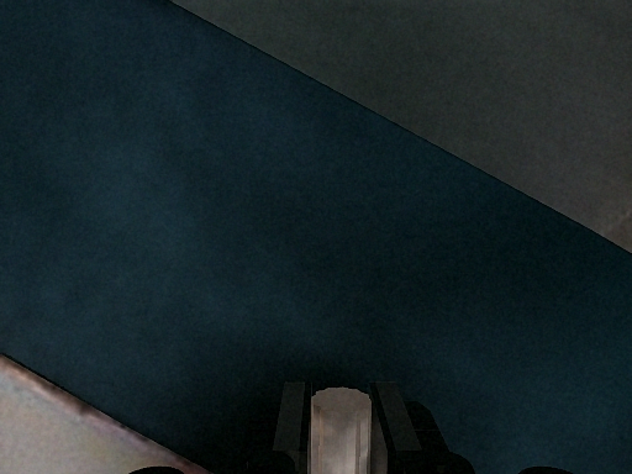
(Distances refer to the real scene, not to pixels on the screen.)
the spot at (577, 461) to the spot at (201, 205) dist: 6in.
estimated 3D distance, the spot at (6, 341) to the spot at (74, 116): 3in.
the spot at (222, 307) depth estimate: 8in.
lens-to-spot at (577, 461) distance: 8in.
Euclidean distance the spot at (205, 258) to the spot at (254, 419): 3in.
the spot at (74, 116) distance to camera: 8in.
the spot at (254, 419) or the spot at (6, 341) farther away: The spot at (6, 341).
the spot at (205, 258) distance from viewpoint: 8in.
